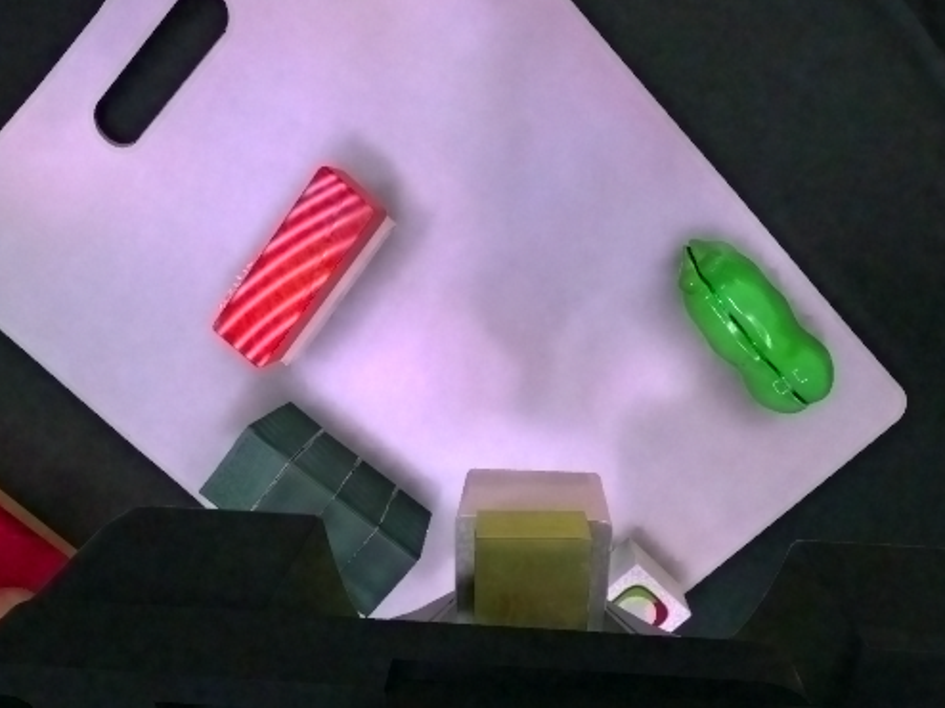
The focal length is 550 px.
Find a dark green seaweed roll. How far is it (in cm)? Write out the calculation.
Location: (243, 462)
Edges: (237, 439), (279, 476)
Size in pixels = √((279 - 237)² + (476 - 439)²) = 56 px
True size ≈ 2.2 cm
Distance = focal length · true size / size in pixels = 550 · 2.2 / 56 = 21.6 cm
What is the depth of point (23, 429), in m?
0.267
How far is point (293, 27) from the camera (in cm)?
21.8
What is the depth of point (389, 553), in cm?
22.6
